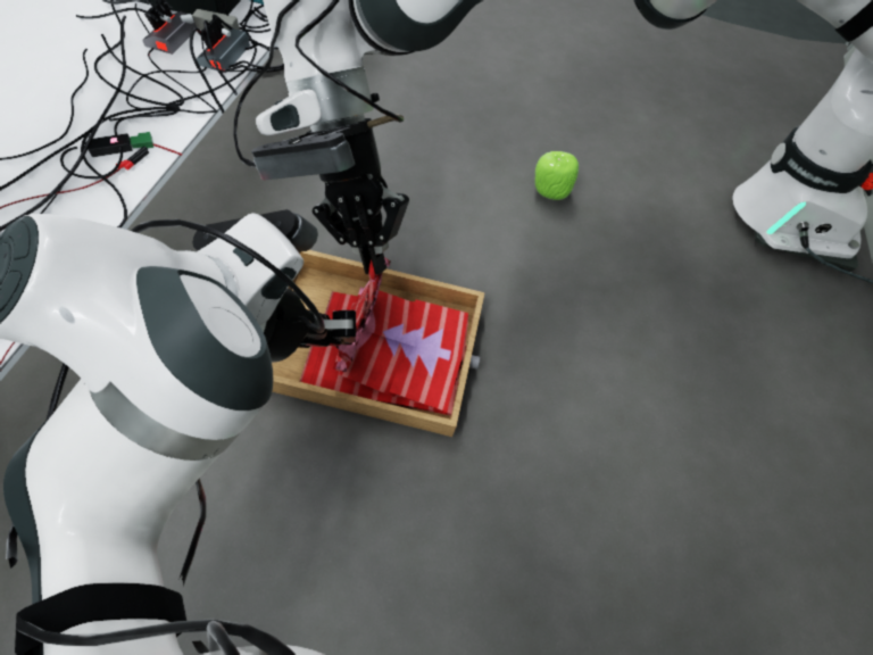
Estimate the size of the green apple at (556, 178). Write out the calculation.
Real size: about 8.0 cm
Edge pixels: (556, 151), (556, 199)
Size in the image = 199 - 151 = 48 px
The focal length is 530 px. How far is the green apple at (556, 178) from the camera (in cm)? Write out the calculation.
Depth = focal length * real size / size in the image = 530 * 8.0 / 48 = 88.3 cm
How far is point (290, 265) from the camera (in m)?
0.42
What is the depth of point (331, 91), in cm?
55.3
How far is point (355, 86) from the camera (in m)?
0.56
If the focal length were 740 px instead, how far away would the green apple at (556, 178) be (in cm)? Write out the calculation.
Depth = focal length * real size / size in the image = 740 * 8.0 / 48 = 123.3 cm
